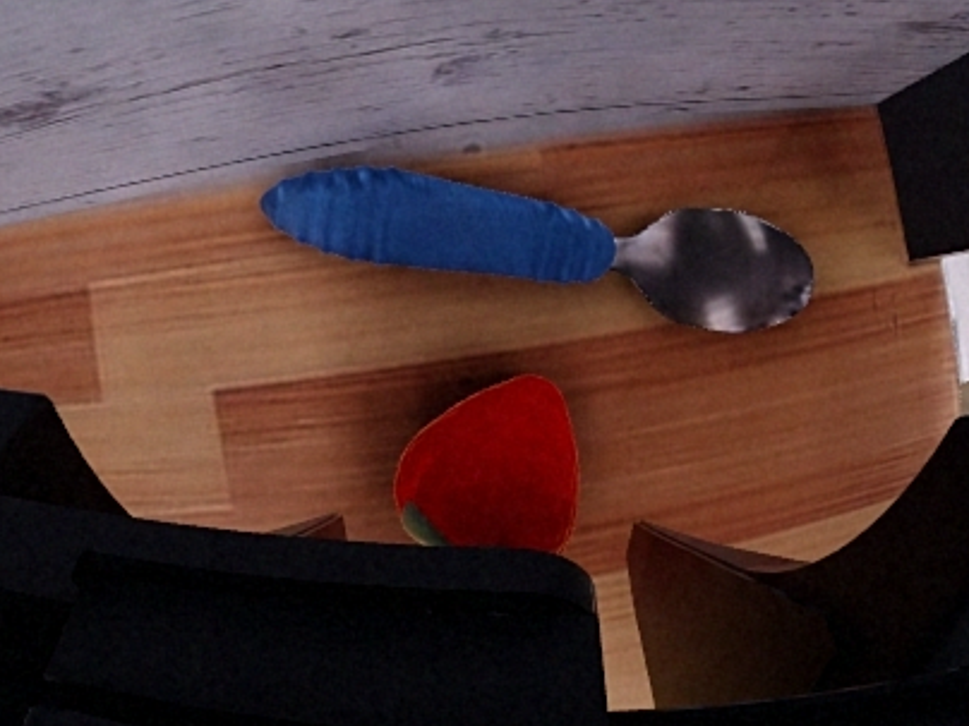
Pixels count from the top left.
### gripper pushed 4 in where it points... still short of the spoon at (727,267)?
No.

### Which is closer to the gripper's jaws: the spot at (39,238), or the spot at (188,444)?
spot at (188,444)

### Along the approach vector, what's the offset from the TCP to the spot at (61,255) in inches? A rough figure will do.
2

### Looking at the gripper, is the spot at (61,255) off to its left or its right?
left

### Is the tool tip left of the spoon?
Yes.

